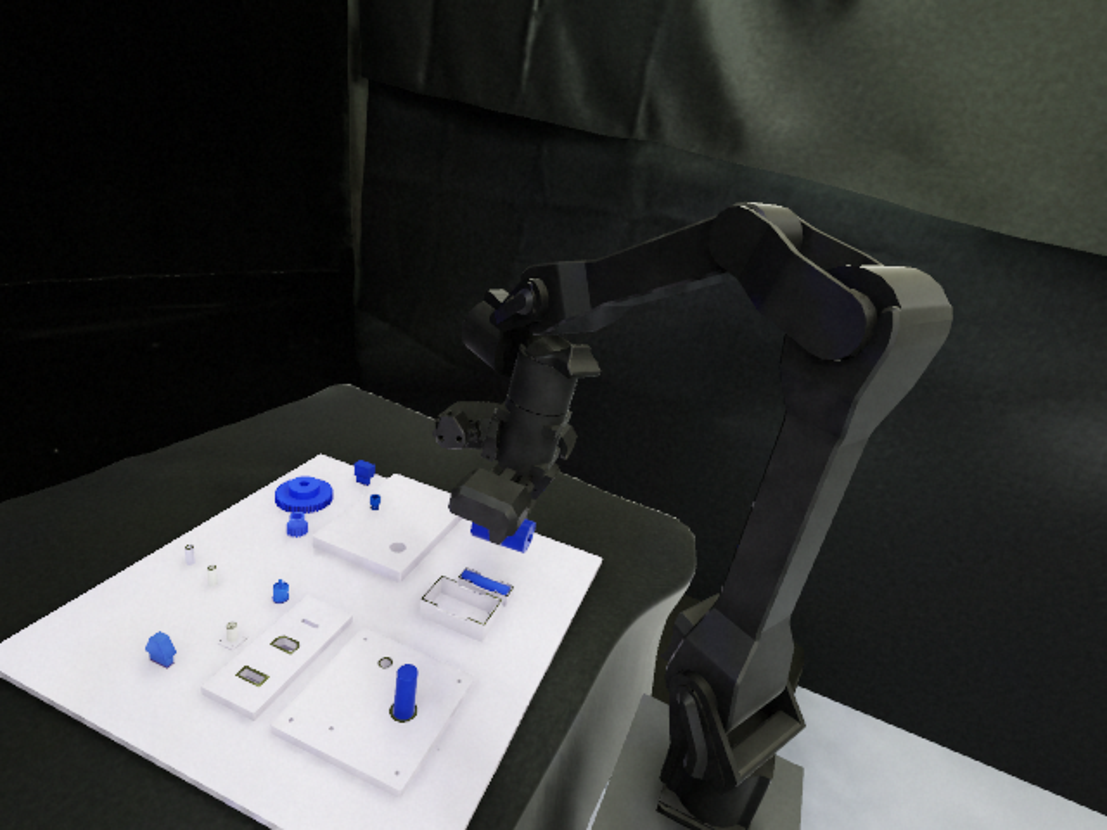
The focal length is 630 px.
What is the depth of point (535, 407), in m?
0.539
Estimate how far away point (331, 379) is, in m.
1.560
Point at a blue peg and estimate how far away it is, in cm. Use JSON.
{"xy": [407, 682], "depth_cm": 45.7}
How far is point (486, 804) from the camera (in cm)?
44.1
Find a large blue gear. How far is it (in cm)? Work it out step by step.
Pixel: (300, 493)
Edges: (275, 494), (333, 494)
Size in pixels = 333 − 275 = 58 px
Real size ≈ 6.1 cm
Depth = focal length × real size ÷ size in pixels = 630 × 6.1 ÷ 58 = 66.3 cm
